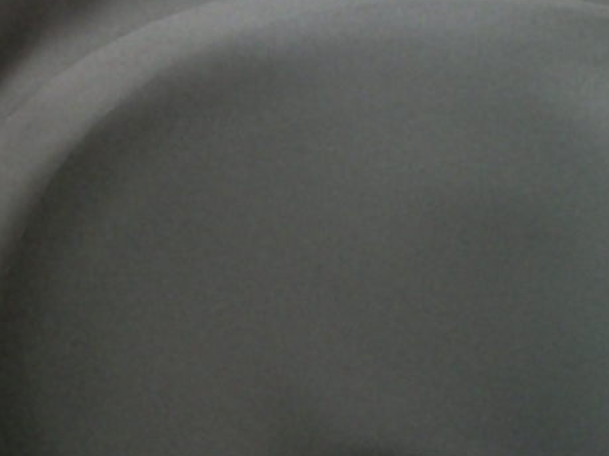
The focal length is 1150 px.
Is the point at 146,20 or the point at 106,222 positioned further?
the point at 106,222

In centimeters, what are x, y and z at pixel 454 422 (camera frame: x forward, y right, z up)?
(10.9, 1.4, -1.8)

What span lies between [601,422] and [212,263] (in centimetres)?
4.1

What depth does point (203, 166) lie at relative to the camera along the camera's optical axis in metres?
0.112

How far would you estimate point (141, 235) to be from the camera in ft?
0.393

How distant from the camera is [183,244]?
0.385 feet

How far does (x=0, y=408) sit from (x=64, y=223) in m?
0.030

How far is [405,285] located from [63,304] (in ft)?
0.143

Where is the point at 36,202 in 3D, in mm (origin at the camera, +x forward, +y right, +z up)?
(122, -29, 3)

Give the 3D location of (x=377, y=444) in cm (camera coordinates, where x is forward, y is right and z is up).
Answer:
(11.4, 0.7, -2.2)

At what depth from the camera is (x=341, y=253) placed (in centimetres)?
10.8

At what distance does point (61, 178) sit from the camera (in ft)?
0.394

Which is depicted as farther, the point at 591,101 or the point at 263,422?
the point at 263,422

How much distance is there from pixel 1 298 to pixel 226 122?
4.0cm

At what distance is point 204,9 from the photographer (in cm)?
9.2

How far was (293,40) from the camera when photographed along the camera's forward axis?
0.333 ft

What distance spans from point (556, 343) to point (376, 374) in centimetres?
1.9

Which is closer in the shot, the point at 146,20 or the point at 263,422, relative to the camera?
the point at 146,20

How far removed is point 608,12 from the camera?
0.082 metres

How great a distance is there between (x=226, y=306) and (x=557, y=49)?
1.73 inches

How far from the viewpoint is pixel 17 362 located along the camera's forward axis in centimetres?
13.6
